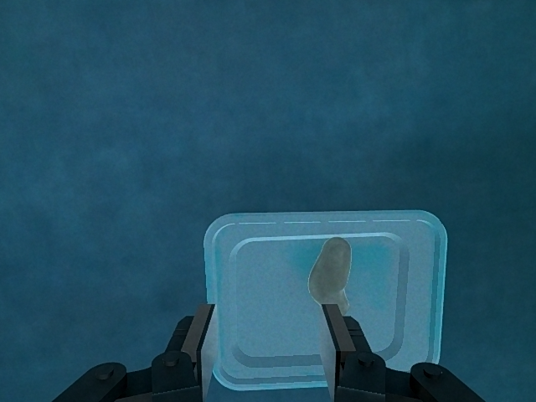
- claw tip to pixel x=468, y=181 distance: 15.9 centimeters
- gripper advance to level with pixel x=511, y=131: 9.2 centimeters
- remaining TCP advance to pixel x=461, y=271: 9.2 centimeters
- sideways alignment to pixel x=511, y=131: right: 14.3 centimeters
